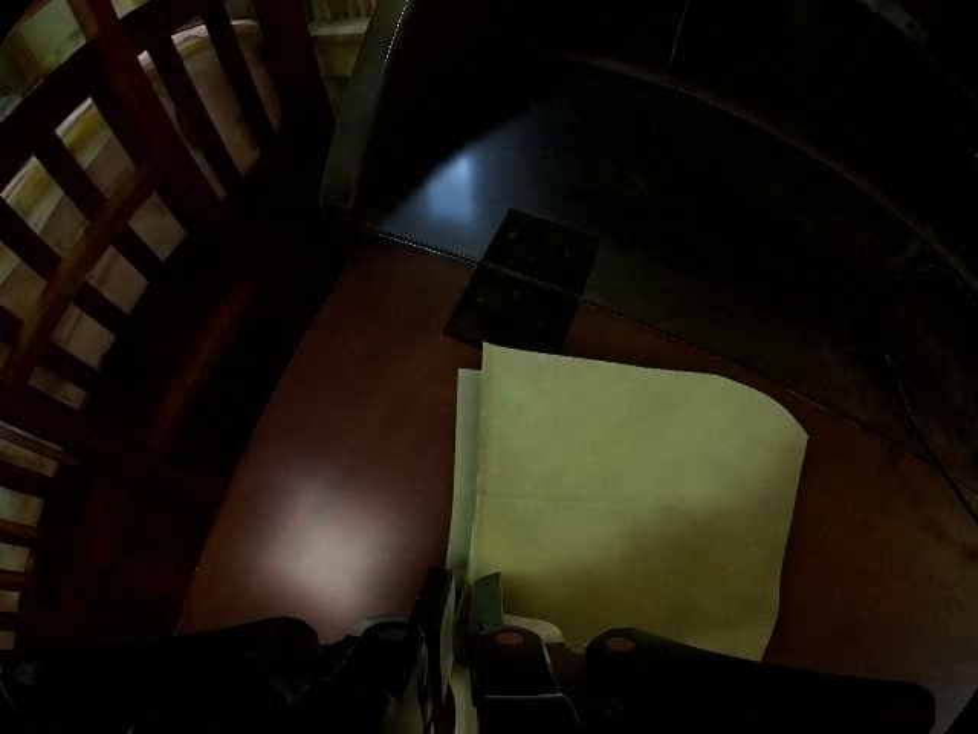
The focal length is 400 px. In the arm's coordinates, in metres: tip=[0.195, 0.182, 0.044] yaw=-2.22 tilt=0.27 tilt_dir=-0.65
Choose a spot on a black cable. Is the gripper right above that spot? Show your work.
Black cable: at (896, 383)
Where the gripper would land: (469, 591)
Error right in the image ≈ 0.213 m
Error up in the image ≈ 0.064 m
Image right, in the arm's axes = (cos(yaw), sin(yaw)) = (cos(-2.22), sin(-2.22)) = (-0.605, -0.797)
Image up, in the arm's axes = (-sin(yaw), cos(yaw)) = (0.797, -0.605)
Move = error right × image right + error up × image up = 0.213 × (-0.605, -0.797) + 0.064 × (0.797, -0.605) = (-0.078, -0.208) m
Goal = tip + move = (0.195, 0.182) + (-0.078, -0.208) = (0.117, -0.026) m
Length of the move = √((-0.078)² + (-0.208)²) = 0.222 m
Lined up (within 0.02 m)? 0.222 ≥ 0.02, so no
